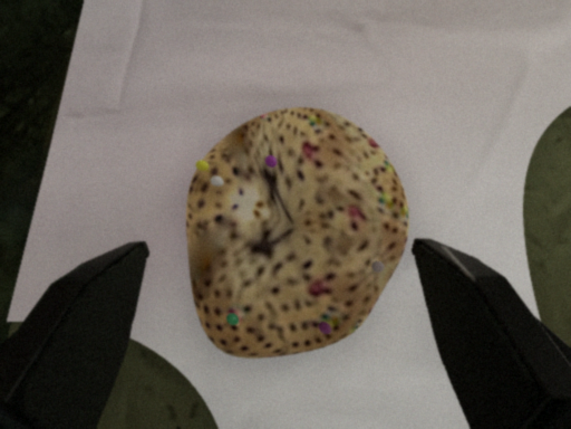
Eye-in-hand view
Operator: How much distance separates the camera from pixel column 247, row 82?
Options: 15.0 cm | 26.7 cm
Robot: 15.0 cm
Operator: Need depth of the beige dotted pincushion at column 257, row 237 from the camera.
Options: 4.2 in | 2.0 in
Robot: 4.2 in
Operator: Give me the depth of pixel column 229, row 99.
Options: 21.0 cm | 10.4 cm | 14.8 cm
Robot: 14.8 cm
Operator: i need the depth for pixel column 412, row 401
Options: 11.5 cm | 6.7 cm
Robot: 11.5 cm
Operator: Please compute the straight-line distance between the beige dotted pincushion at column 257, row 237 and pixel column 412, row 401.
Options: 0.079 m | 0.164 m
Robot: 0.079 m
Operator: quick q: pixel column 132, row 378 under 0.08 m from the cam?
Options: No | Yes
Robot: No
